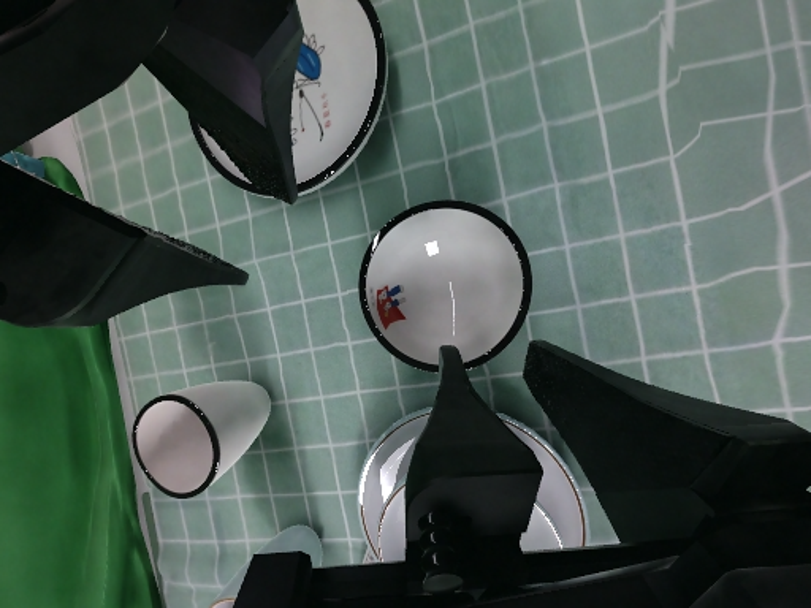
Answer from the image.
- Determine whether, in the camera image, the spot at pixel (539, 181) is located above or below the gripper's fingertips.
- Above
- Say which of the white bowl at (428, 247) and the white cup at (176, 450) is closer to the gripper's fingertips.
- The white bowl
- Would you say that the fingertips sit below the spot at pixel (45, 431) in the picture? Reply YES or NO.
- NO
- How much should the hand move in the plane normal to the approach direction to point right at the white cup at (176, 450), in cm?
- Left by 22.9 cm, down by 12.1 cm
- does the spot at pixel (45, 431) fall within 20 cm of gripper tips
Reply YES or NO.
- NO
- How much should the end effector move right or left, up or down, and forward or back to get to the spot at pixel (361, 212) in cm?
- Left by 7.3 cm, up by 6.1 cm, forward by 14.0 cm
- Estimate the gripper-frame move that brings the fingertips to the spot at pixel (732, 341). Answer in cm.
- Right by 19.4 cm, down by 2.1 cm, forward by 4.3 cm
